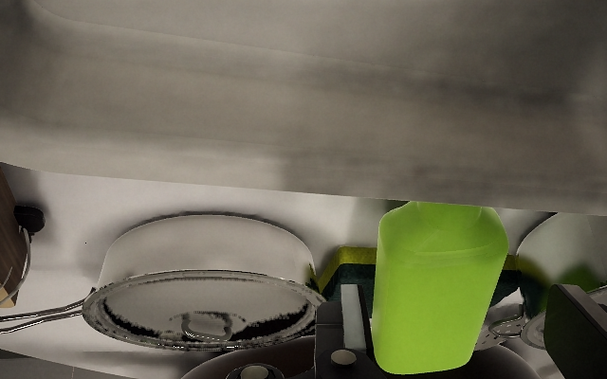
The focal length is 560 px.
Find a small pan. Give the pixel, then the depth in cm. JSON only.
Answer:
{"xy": [264, 245], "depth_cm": 20.5}

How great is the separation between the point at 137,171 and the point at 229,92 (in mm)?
28

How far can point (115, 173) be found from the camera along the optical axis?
0.12m

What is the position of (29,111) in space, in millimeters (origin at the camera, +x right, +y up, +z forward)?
(-56, 16, 115)

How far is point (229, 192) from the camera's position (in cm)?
19.8

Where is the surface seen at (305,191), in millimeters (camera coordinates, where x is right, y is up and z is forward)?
(1, -1, 137)

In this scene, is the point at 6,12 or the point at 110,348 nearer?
the point at 6,12

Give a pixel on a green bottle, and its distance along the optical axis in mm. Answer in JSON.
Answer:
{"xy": [426, 319], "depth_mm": 206}

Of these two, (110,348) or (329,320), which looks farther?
(110,348)

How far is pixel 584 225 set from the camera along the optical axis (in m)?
0.20

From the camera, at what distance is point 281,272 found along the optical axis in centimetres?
20.3

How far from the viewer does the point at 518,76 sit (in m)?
0.14

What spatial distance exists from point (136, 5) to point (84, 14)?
0.01m

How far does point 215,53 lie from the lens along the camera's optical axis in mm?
131

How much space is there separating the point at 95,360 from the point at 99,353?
0.055 ft

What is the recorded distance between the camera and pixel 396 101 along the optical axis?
0.14m

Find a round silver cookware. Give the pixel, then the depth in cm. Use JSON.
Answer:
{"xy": [174, 310], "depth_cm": 21.3}

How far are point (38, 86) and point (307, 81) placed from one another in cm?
6.0

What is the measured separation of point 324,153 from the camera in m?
0.13

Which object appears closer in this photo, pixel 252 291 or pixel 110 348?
pixel 252 291
